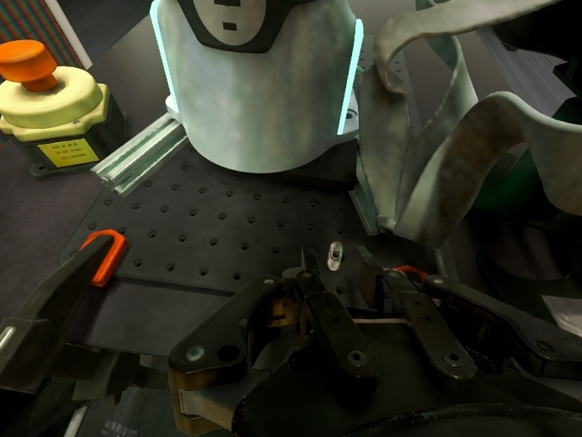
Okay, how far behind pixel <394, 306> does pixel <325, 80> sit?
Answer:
approximately 78 millimetres
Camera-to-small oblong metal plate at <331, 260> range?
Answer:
approximately 198 millimetres
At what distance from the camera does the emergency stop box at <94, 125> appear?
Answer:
approximately 246 millimetres
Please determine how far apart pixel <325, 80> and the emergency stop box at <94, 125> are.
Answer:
approximately 219 millimetres
